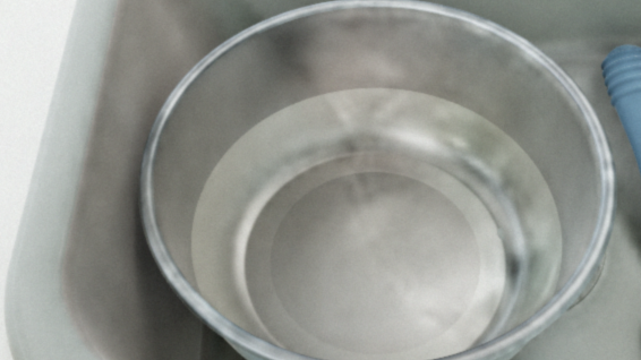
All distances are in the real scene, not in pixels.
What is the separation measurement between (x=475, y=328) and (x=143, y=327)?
91mm

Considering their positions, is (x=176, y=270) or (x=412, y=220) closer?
(x=176, y=270)

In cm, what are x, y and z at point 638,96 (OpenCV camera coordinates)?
(10.0, -2.6, 24.4)

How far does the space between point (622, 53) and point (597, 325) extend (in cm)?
9.7

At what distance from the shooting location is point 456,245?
0.766 feet

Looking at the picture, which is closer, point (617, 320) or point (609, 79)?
point (617, 320)

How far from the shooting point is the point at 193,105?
0.707 ft

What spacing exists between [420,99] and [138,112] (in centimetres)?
9.1

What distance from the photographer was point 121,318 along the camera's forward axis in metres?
0.176

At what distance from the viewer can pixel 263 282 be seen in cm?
23.0

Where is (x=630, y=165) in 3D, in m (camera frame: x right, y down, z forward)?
(0.099, -0.005, 0.248)

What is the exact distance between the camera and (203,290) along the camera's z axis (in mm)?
213

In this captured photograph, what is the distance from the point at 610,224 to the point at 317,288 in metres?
0.087

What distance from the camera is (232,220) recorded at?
240 millimetres

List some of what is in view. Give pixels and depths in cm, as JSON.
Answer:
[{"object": "silver metal pot", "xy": [391, 251], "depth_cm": 23.3}]

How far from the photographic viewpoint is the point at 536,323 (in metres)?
0.164

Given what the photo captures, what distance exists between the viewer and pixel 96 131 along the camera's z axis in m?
0.181

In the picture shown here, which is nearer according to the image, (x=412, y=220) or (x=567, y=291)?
(x=567, y=291)
